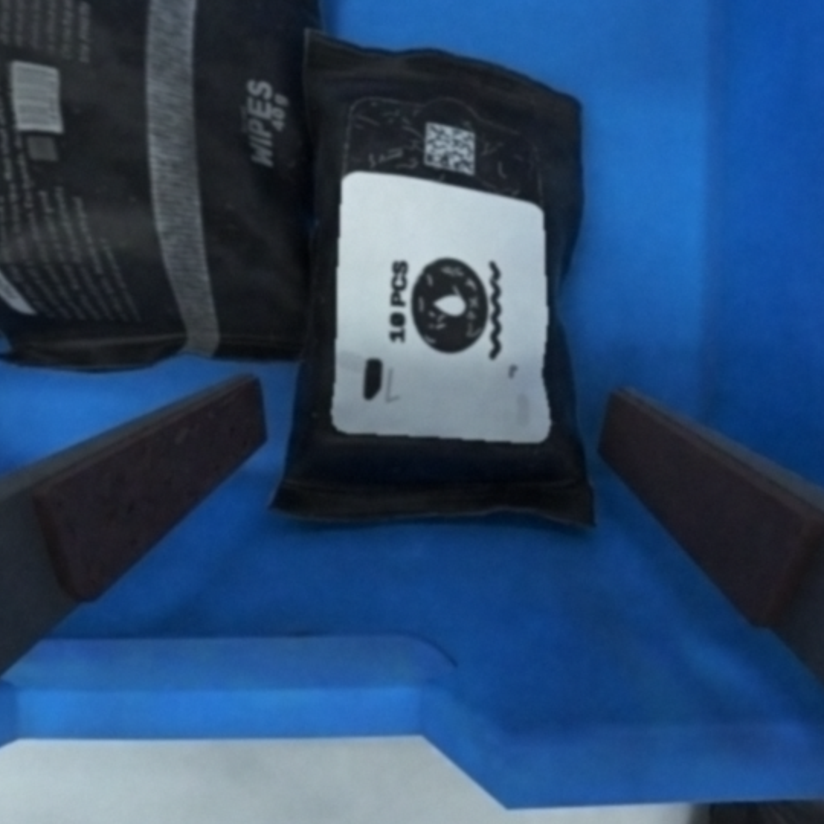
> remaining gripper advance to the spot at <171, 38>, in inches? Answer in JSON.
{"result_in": 0.7}
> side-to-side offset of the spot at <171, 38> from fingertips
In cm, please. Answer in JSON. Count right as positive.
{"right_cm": -6.4}
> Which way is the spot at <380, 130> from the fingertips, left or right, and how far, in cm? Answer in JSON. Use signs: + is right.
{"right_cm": -1.4}
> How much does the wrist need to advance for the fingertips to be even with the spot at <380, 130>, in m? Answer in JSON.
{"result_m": 0.019}
